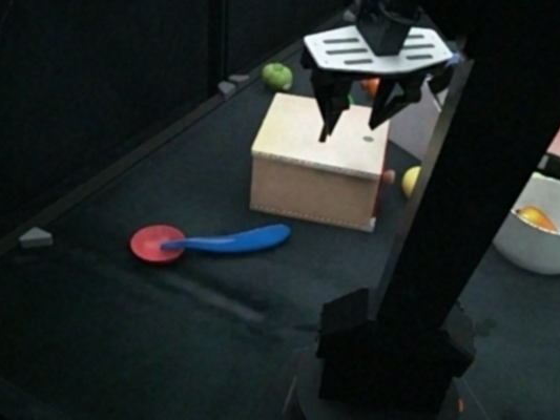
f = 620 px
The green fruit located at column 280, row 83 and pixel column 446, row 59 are 40.7cm apart.
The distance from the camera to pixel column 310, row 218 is 72.8cm.
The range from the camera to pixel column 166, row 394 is 52.6cm.
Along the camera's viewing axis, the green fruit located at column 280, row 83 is 97.3cm out.
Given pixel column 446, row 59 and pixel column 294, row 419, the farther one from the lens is pixel column 446, row 59.
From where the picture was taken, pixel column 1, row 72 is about 67.0cm away.
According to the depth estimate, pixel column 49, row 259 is 64.4cm from the camera.
